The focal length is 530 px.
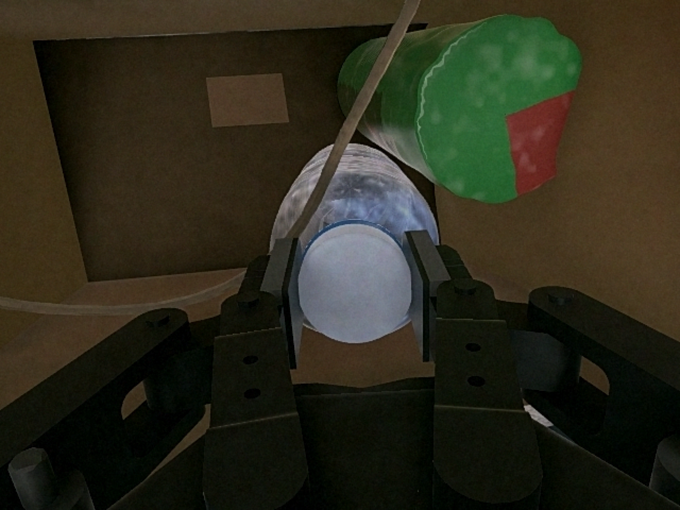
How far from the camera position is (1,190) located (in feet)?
0.836

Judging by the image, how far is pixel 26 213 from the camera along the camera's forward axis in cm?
28.3

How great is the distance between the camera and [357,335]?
0.486 feet

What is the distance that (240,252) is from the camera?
413mm

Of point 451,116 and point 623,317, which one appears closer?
point 623,317

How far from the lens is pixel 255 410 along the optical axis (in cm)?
7.5

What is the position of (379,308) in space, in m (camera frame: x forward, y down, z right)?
(0.146, 0.015, 0.011)

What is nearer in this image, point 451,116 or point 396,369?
point 451,116

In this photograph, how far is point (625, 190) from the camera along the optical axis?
7.28 inches

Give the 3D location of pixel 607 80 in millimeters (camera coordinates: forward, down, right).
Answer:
(181, -60, 91)

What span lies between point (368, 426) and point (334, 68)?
0.336m

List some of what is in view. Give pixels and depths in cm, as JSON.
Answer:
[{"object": "green snack package", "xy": [482, 82], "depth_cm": 18.7}]

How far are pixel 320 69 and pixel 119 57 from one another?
13.5 cm

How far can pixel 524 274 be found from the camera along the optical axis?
0.296 meters

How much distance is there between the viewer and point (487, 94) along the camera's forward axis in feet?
0.621

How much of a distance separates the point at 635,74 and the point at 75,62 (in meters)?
0.332

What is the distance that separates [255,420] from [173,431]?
1.80 inches

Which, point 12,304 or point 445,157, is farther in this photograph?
point 445,157
